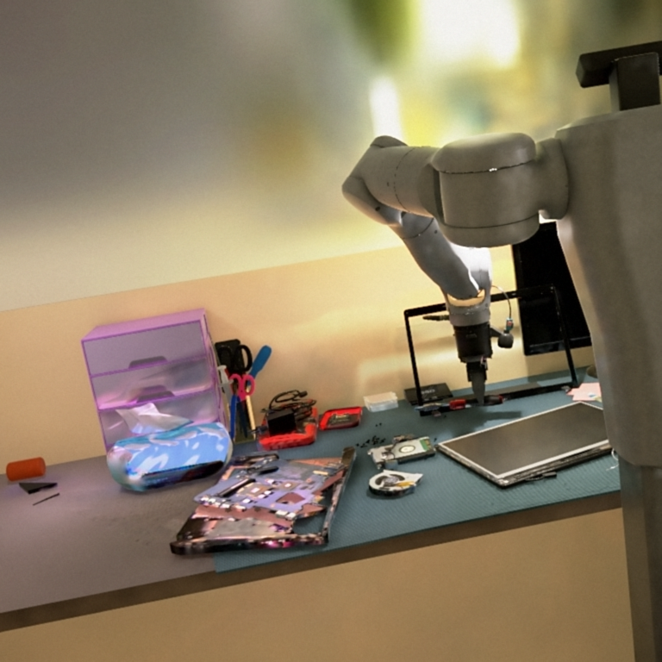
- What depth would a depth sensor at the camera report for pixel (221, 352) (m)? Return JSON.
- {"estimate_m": 1.54}
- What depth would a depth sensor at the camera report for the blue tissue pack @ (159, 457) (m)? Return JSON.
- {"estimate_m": 1.29}
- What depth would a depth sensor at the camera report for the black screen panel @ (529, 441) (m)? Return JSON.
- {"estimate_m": 1.24}
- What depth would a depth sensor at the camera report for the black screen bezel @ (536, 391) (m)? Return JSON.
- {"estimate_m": 1.49}
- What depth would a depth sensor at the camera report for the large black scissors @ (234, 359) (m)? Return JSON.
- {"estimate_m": 1.54}
